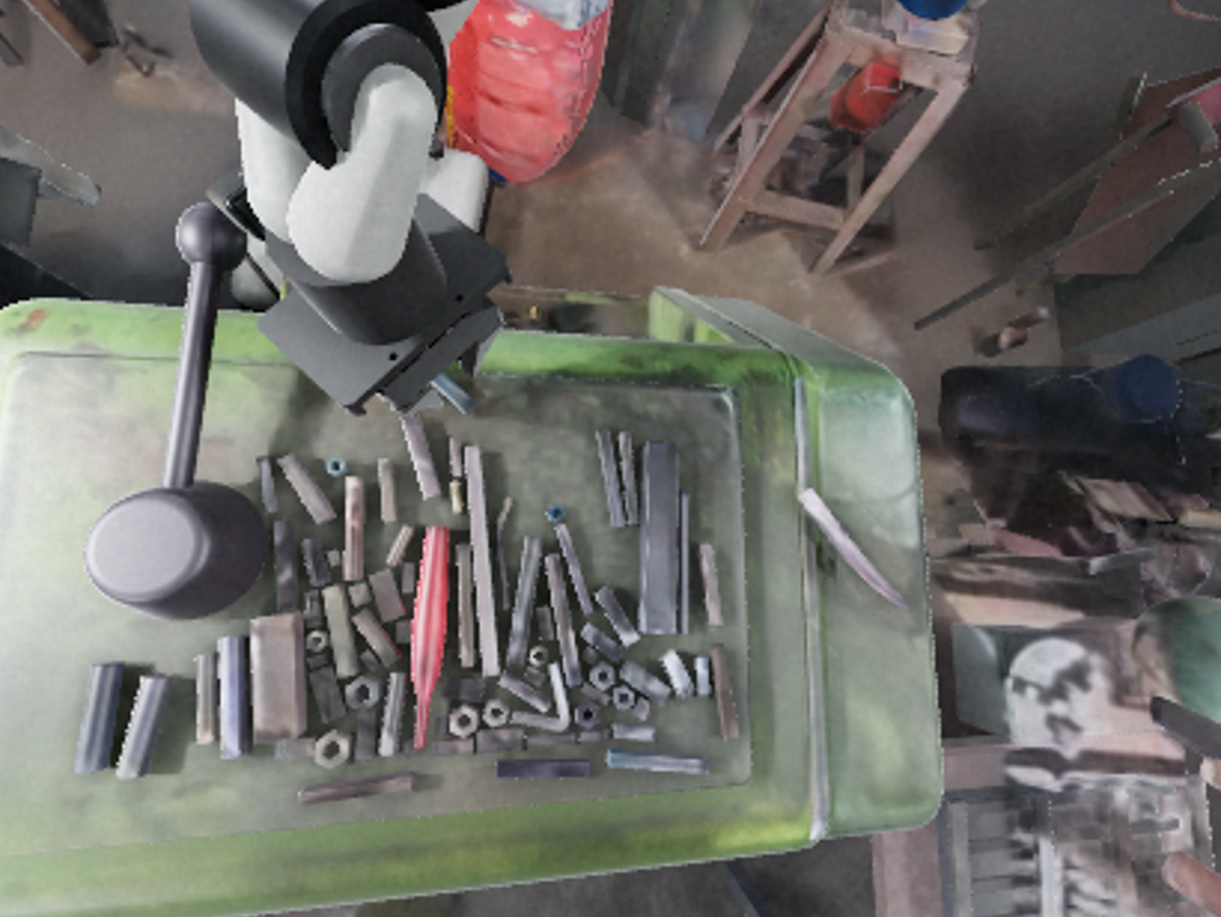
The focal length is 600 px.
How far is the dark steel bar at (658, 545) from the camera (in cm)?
38.8
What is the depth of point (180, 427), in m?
0.325
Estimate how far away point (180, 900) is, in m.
0.338
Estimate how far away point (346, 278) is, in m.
0.222
